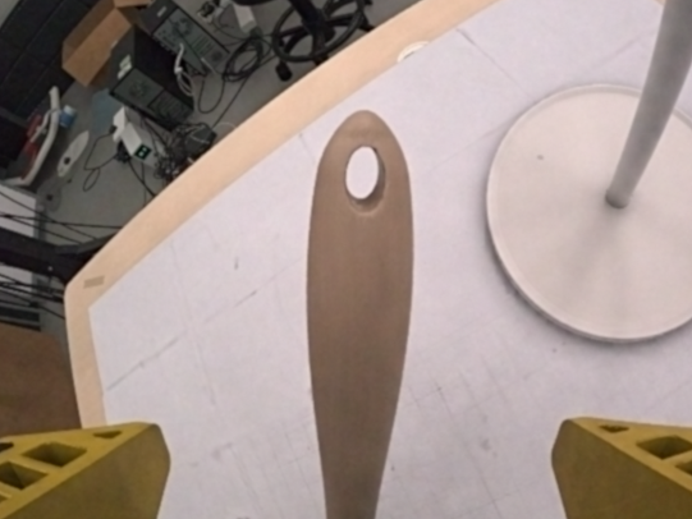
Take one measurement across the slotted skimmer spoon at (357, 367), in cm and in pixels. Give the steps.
Real size ~ 2.4 cm
Edge pixels: (309, 365), (404, 369)
Apparent size = sqrt((404 - 309)**2 + (369 - 365)**2) = 95 px
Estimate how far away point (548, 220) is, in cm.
28.4
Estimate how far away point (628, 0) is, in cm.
30.3
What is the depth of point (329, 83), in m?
0.459
